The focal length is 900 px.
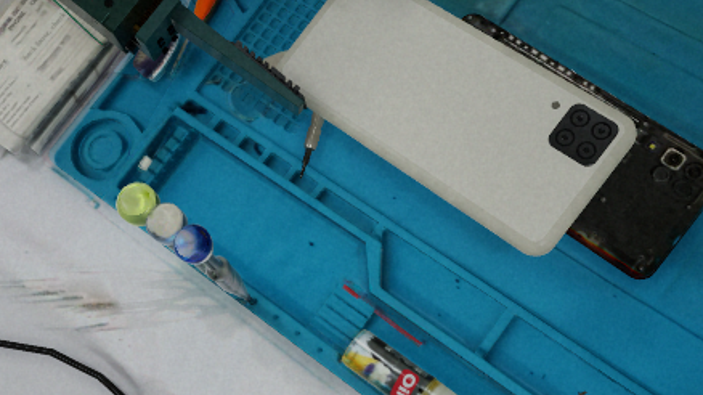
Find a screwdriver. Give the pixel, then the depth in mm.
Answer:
(134,203), 376 mm

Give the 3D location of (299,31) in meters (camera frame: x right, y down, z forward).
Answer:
(-0.032, -0.099, 0.544)

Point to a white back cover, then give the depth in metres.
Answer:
[400,84], 0.449 metres

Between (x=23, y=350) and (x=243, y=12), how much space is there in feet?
0.79

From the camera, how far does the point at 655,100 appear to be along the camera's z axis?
0.51 meters

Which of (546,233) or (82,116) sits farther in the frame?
(82,116)

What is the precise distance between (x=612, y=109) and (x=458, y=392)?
159 millimetres

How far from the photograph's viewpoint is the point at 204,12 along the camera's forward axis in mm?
545

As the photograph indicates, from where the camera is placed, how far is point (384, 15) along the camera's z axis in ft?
1.52

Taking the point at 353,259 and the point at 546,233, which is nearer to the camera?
the point at 546,233

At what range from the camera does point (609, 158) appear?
0.42 m

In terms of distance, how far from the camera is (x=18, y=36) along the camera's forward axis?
21.58 inches

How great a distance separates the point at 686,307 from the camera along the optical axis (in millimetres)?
468

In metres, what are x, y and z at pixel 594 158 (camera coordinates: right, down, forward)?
(0.109, -0.017, 0.420)

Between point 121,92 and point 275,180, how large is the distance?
0.391 feet

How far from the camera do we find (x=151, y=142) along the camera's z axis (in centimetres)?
52.2

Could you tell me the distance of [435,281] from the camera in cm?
48.6

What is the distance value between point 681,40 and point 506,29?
0.304 ft

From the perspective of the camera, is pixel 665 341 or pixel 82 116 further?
pixel 82 116
